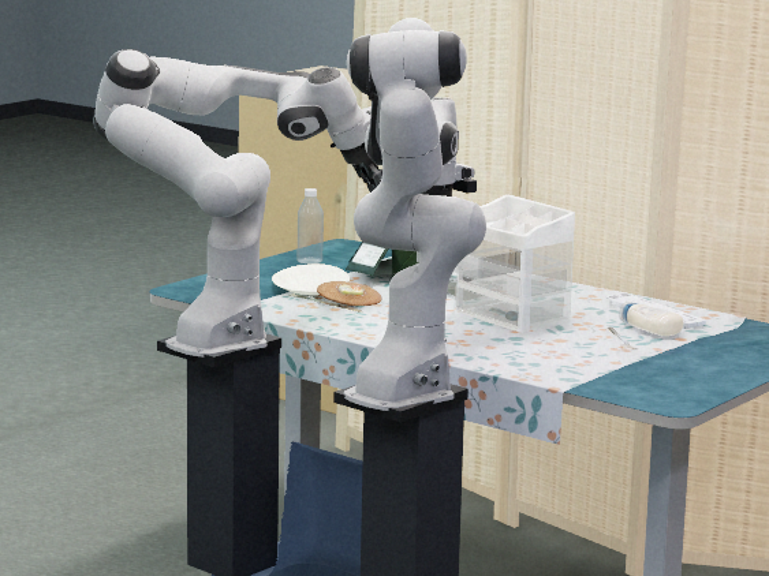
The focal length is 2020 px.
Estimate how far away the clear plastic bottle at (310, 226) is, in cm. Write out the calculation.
True size ≈ 16.5 cm
Opposite edges: (310, 196), (310, 263)
Apparent size = 263 - 196 = 67 px
Distance from the camera = focal length · true size / apparent size = 2020 · 16.5 / 67 = 497.5 cm
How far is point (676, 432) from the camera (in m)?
4.234
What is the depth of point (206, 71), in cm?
437.4
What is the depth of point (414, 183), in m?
3.752
